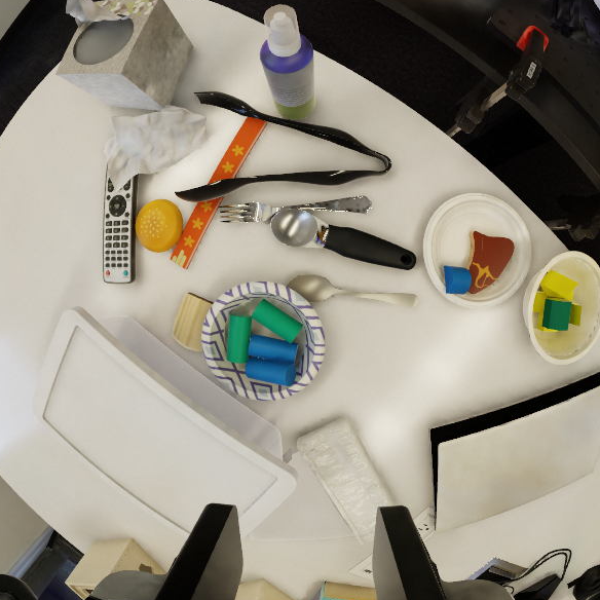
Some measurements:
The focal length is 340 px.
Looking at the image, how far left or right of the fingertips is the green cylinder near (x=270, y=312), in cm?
5.7 cm left
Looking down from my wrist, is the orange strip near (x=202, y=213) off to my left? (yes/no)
Yes
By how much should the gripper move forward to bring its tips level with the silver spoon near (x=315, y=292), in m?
~0.359 m
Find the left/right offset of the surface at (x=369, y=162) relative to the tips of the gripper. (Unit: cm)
6.4 cm right
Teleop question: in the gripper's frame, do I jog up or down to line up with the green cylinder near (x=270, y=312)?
Up
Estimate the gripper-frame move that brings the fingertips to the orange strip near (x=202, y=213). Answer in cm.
14.9 cm left, then 18.6 cm up, then 33.7 cm forward
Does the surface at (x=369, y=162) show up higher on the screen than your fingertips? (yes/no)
Yes
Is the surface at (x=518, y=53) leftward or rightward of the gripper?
Right
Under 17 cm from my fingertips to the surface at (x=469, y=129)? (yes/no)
No
